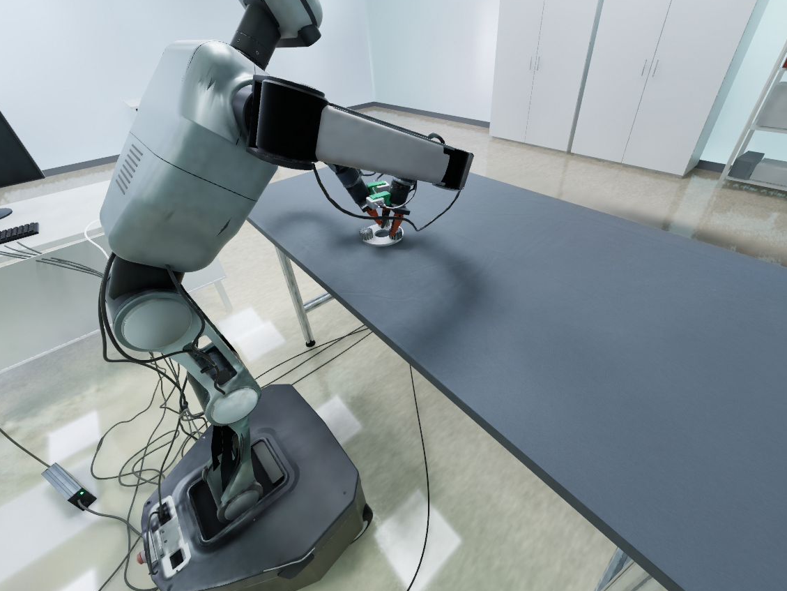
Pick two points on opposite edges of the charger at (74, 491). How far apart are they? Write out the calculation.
Actual span ~ 23.4 cm
Edges: (49, 466), (89, 506)
Apparent span = sqrt((89 - 49)**2 + (506 - 466)**2) = 57 px
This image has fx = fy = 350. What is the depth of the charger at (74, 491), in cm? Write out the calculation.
Depth = focal length * actual span / apparent span = 350 * 23.4 / 57 = 143.7 cm
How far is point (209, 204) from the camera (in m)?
0.558
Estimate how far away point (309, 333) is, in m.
1.907
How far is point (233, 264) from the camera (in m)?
2.684
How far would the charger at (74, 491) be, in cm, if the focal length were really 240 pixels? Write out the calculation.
Depth = focal length * actual span / apparent span = 240 * 23.4 / 57 = 98.5 cm
